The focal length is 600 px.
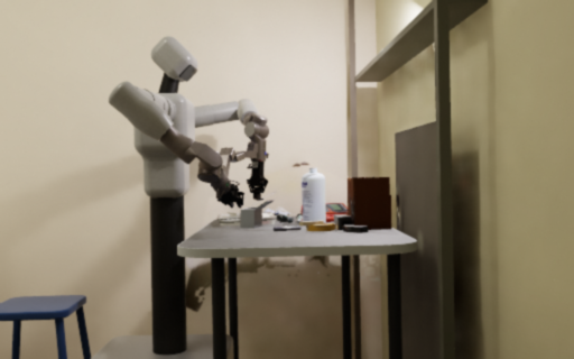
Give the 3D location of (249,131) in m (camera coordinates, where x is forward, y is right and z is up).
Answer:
(2.321, -0.145, 0.185)

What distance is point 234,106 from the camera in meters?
2.60

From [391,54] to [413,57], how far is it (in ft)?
0.39

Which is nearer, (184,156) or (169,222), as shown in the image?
(184,156)

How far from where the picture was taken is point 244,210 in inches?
85.58

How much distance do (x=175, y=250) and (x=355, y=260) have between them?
0.94 metres

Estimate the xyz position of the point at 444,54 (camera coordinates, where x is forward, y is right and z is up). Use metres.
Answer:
(1.522, 0.400, 0.317)

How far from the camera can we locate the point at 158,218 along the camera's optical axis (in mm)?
2254

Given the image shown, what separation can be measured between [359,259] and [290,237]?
106.9 centimetres

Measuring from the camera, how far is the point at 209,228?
221.0 centimetres

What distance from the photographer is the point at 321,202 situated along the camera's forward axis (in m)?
2.21

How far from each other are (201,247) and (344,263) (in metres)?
1.14

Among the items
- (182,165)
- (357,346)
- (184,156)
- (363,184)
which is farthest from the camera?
(357,346)

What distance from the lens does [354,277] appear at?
2.83 m

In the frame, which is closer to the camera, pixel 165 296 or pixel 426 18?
pixel 426 18

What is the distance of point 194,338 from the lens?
2481 millimetres

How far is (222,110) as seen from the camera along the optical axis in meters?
2.57
